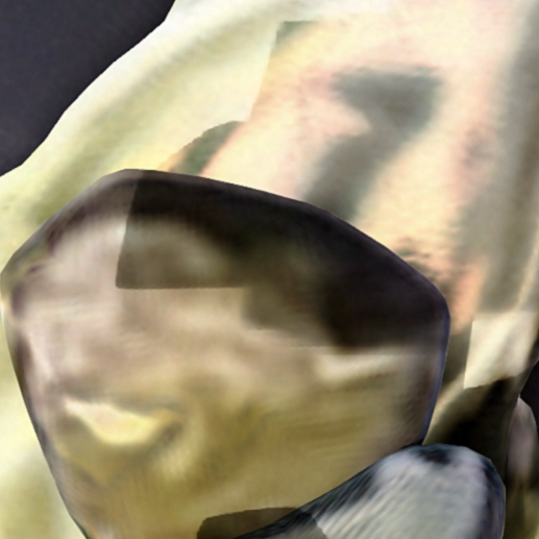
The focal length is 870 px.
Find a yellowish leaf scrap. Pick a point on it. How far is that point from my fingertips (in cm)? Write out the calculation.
Where the fingertips would meet: at (303, 343), depth ≈ 7.1 cm
Yellowish leaf scrap: at (157, 340), depth ≈ 10.1 cm
Ahead = object depth − fingertip depth = 10.1 − 7.1 = 3.0 cm
Right of the fingertips ≈ -1.7 cm
Down from the fingertips ≈ 0.4 cm
Distance = √(ahead² + right² + down²) = √(3.0² + (-1.7)² + 0.4²) = 3.5 cm
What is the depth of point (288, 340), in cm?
10.0
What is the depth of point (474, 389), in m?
0.11
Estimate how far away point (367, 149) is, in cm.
11.1
